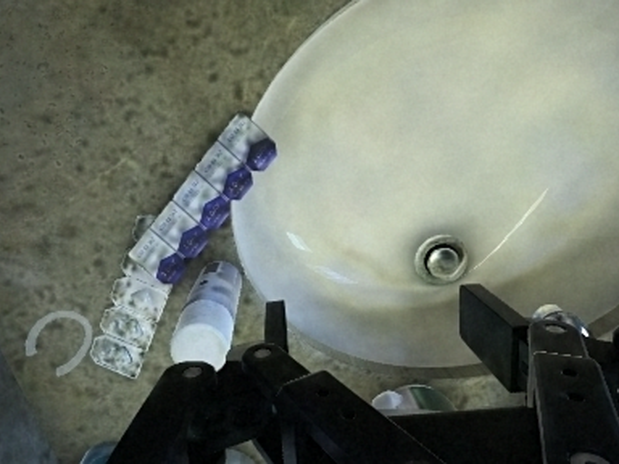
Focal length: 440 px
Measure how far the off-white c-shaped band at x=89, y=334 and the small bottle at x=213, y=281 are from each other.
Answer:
13.7 centimeters
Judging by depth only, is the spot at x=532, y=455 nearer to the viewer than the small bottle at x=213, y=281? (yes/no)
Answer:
yes
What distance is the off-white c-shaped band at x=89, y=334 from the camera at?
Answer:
35.6 centimeters
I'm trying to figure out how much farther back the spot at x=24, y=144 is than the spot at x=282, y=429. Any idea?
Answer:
22.7 centimeters
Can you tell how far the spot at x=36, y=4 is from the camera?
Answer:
30.3 centimeters
